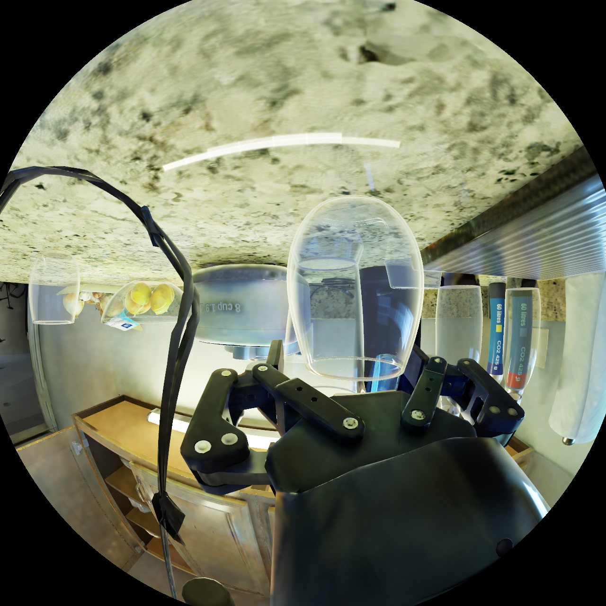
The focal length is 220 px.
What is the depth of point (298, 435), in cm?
6.9
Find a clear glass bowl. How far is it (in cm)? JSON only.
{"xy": [131, 302], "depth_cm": 38.6}
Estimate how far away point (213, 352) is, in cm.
67.5
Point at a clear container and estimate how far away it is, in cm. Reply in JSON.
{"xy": [518, 322], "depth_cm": 26.8}
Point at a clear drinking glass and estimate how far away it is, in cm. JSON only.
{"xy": [348, 278], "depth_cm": 10.0}
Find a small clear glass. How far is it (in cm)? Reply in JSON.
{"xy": [57, 268], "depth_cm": 14.2}
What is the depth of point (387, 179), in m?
0.10
